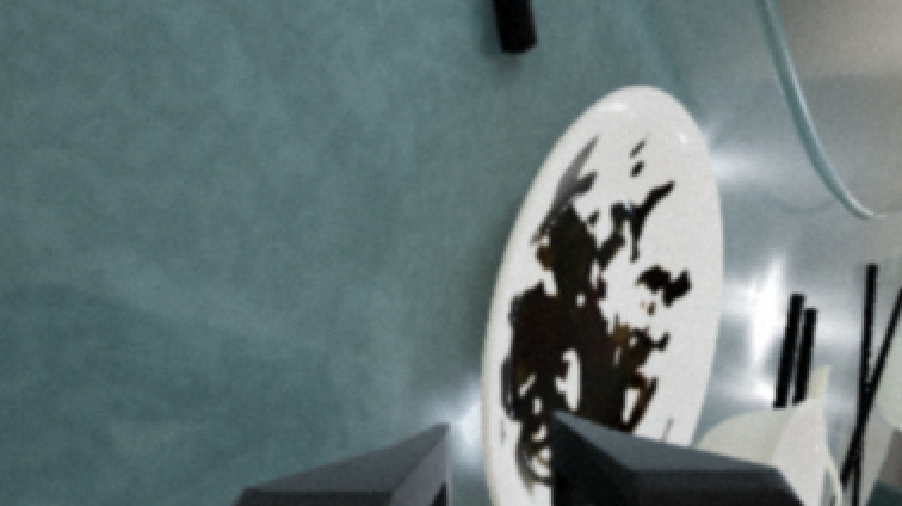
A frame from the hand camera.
TCP lateral offset to the point at (604, 266) (millimetres; positive means right) = +34
TCP move to the point at (554, 297) (L/R, U/D, F/B) (millimetres; positive means right and up and forward) = +16, +15, +59
the point at (705, 227) distance from fingertips (millimetres) = 134
the point at (604, 266) depth along approach from the gripper tips (millimetres) = 83
